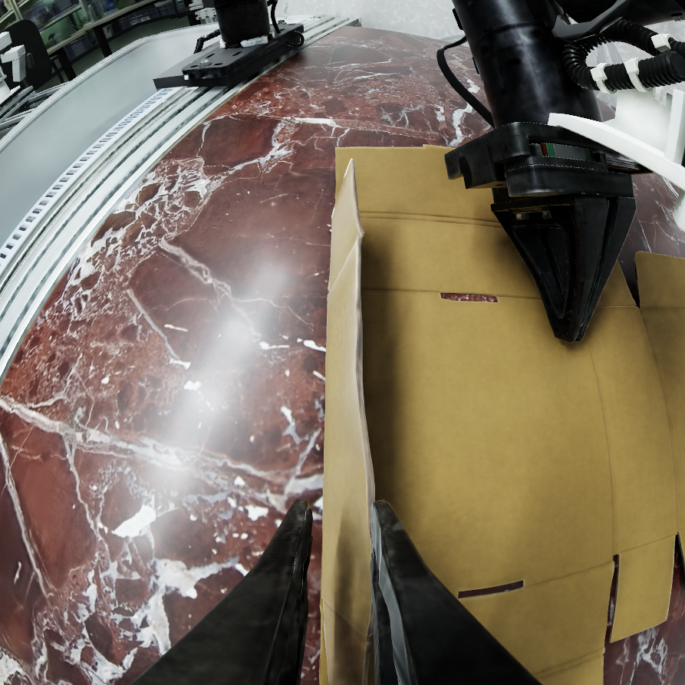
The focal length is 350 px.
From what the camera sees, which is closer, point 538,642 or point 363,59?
point 538,642

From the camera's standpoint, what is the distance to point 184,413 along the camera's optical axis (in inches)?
5.89

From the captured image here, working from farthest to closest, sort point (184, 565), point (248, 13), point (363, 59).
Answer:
point (363, 59) > point (248, 13) > point (184, 565)

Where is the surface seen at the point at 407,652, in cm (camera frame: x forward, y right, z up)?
(3.8, 1.1, -4.8)

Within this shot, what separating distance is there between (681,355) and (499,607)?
188mm

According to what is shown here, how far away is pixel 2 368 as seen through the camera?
0.16 metres

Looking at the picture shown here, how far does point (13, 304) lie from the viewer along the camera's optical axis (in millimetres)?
180

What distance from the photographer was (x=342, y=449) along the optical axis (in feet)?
0.41

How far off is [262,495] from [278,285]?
0.347 feet

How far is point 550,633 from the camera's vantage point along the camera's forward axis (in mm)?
101

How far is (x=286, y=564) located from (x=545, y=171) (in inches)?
5.69

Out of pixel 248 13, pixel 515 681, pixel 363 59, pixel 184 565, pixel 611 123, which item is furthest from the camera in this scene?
pixel 363 59

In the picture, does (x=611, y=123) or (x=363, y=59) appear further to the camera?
(x=363, y=59)

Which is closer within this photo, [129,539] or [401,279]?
[129,539]

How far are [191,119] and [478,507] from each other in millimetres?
399

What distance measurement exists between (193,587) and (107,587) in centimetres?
5.0

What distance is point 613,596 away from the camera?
106mm

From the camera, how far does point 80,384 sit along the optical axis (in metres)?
0.15

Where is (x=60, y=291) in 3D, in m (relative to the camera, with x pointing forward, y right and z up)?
(0.183, -0.194, 0.038)

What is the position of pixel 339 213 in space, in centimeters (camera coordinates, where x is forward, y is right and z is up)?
(17.5, -0.1, 6.8)

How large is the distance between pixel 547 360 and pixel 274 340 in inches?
5.58

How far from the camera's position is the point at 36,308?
0.584ft

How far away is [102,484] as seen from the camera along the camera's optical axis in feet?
0.43
